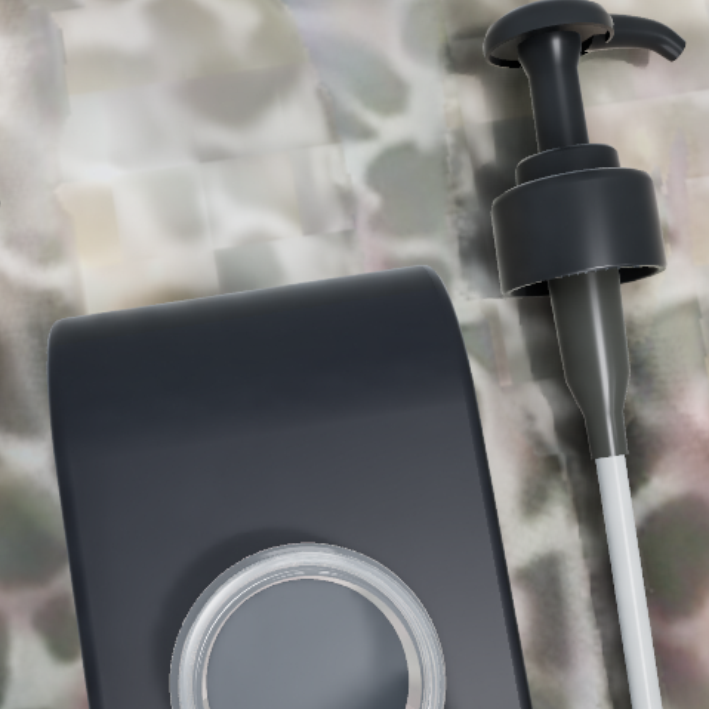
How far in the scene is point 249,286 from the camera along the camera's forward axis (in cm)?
27.1

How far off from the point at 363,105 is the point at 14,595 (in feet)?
0.392

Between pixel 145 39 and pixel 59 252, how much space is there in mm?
48

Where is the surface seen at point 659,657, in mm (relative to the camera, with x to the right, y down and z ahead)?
(59, 58, 261)

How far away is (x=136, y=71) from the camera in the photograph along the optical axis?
0.912 feet

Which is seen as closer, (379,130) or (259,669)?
(259,669)

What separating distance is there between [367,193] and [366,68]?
0.086ft

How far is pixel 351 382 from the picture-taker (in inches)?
6.29

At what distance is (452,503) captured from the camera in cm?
15.7

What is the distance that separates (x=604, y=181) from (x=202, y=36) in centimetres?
9.0

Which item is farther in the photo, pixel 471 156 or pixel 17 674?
pixel 471 156

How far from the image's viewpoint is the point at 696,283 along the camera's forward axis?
277mm

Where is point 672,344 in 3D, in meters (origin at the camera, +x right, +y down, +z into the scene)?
(0.063, -0.002, 0.274)

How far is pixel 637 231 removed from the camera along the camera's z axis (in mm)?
246

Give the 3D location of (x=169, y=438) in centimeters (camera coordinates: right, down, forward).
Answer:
(-2.1, 1.0, 15.7)

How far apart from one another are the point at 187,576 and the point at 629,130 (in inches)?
6.49

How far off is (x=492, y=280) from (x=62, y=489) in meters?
0.137

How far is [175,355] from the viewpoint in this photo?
16.2cm

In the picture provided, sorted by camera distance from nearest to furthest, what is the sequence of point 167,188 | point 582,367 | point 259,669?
point 259,669, point 582,367, point 167,188

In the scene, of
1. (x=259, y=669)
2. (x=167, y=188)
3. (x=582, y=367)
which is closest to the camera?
(x=259, y=669)

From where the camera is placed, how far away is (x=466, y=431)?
159 millimetres

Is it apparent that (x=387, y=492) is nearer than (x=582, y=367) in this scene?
Yes

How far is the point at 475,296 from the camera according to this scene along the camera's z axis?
273 mm
